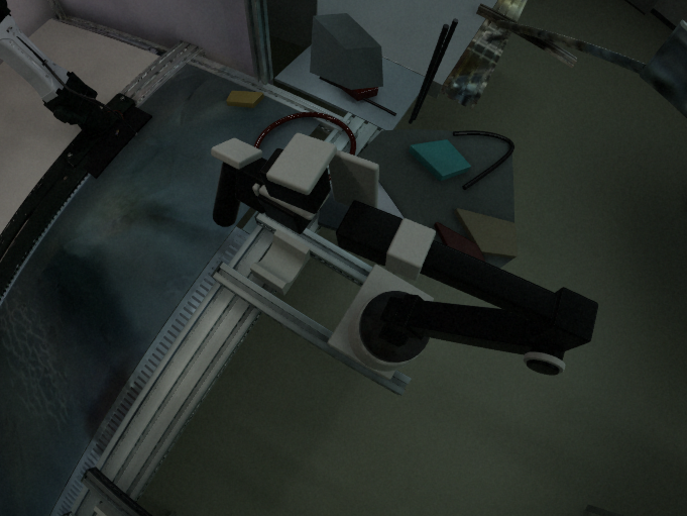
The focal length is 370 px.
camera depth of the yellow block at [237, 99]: 68 cm
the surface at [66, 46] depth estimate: 75 cm
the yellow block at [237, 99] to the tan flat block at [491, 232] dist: 56 cm
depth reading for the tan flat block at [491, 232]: 62 cm
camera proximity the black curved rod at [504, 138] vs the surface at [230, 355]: the surface at [230, 355]
